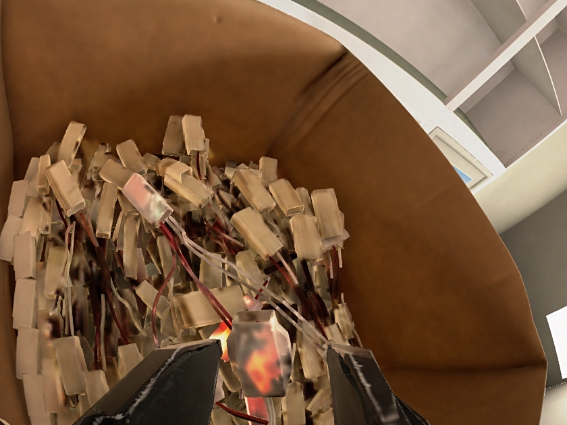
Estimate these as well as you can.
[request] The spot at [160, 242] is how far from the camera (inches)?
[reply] 5.8
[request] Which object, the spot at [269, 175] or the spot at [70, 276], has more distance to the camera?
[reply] spot at [269, 175]
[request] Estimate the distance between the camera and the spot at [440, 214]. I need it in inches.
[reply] 6.2
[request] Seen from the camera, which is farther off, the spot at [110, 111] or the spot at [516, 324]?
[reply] spot at [110, 111]
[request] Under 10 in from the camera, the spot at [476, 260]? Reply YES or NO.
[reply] YES
